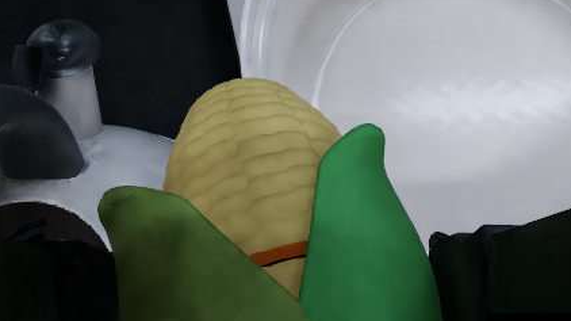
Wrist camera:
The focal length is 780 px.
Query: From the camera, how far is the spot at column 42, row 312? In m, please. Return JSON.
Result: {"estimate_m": 0.091}
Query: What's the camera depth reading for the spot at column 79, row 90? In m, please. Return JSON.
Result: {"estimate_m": 0.219}
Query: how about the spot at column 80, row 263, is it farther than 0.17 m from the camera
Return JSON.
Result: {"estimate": false}
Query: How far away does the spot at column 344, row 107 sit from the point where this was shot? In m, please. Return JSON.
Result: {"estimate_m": 0.231}
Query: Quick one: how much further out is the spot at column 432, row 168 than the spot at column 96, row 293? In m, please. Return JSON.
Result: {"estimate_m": 0.116}
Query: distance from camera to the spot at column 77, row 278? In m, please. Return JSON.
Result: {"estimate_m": 0.099}
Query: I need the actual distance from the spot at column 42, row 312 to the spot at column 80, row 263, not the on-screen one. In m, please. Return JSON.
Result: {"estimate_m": 0.008}
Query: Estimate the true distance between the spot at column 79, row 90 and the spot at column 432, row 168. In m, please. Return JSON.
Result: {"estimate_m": 0.102}
